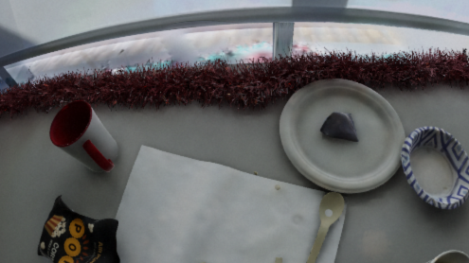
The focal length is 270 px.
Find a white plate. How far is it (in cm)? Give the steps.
Pixel: (387, 132)
Endpoints: (288, 99), (396, 171)
Size in the image = sqrt((396 - 288)^2 + (171 - 99)^2) = 130 px
Actual size ≈ 21.7 cm
Distance from the camera = focal length * actual size / size in the image = 270 * 21.7 / 130 = 45.1 cm
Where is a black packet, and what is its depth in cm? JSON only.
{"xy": [82, 249], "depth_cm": 30.2}
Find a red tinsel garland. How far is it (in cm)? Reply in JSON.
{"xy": [85, 89], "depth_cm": 48.5}
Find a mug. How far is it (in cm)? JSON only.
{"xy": [72, 123], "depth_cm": 38.0}
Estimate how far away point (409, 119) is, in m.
0.460
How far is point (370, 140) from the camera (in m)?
0.435
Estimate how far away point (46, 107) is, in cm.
49.8
